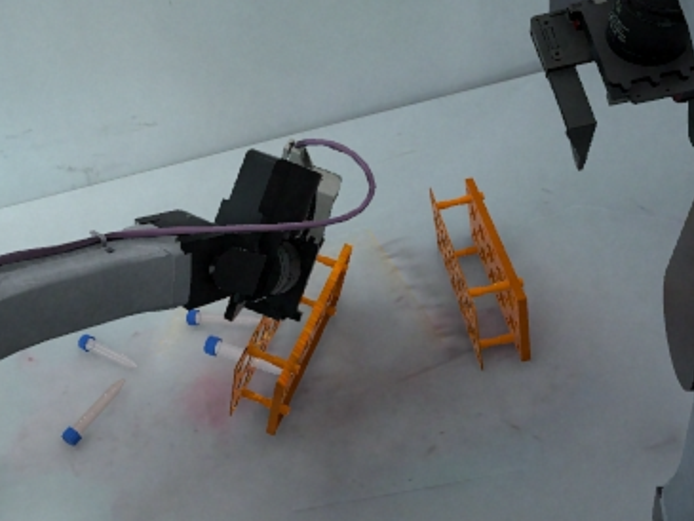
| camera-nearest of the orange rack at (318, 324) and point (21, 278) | Point (21, 278). |
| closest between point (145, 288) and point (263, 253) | Point (145, 288). |
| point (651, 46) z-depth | 0.549 m. |
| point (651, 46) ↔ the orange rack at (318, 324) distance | 0.496 m. |
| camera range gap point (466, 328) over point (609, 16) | 0.355 m. |
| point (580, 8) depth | 0.593 m. |
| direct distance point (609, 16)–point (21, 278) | 0.448 m. |
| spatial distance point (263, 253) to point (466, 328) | 0.354 m. |
